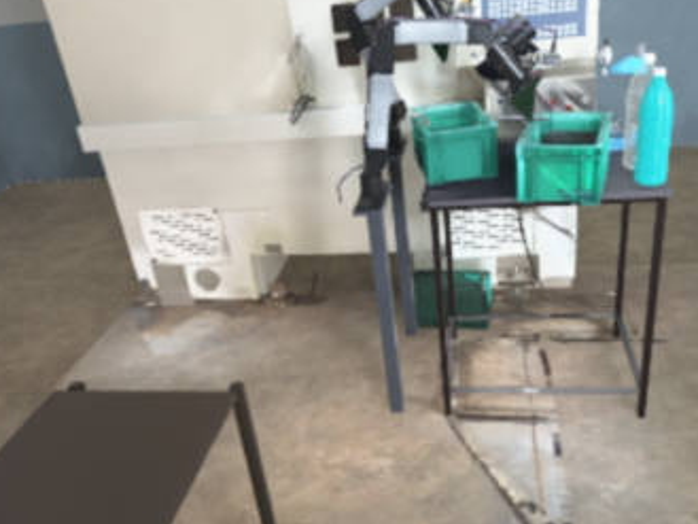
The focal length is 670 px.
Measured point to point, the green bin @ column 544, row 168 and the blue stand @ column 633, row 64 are 0.5 m apart.
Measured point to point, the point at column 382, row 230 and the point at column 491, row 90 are 0.6 m apart.
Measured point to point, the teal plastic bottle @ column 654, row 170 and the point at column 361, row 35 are 1.0 m apart.
